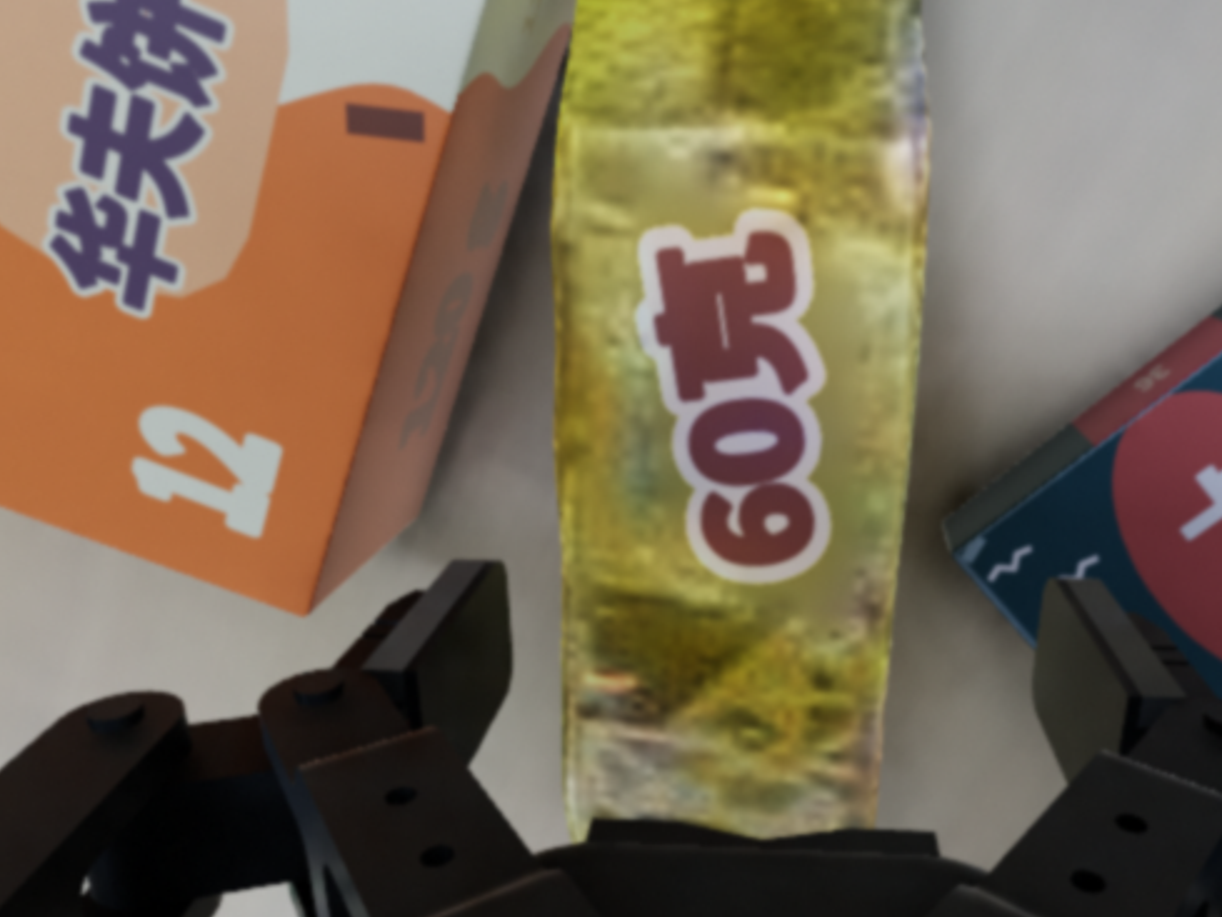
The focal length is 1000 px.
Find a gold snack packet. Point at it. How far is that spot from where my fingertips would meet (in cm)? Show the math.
Where the fingertips would meet: pixel (772, 619), depth ≈ 15.5 cm
Gold snack packet: pixel (723, 628), depth ≈ 17.2 cm
Ahead = object depth - fingertip depth = 17.2 - 15.5 = 1.7 cm
Right of the fingertips ≈ -0.8 cm
Down from the fingertips ≈ 0.4 cm
Distance = sqrt(ahead^2 + right^2 + down^2) = sqrt(1.7^2 + (-0.8)^2 + 0.4^2) = 1.9 cm
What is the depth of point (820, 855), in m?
0.085
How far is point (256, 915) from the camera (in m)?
0.257
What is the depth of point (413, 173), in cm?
13.9
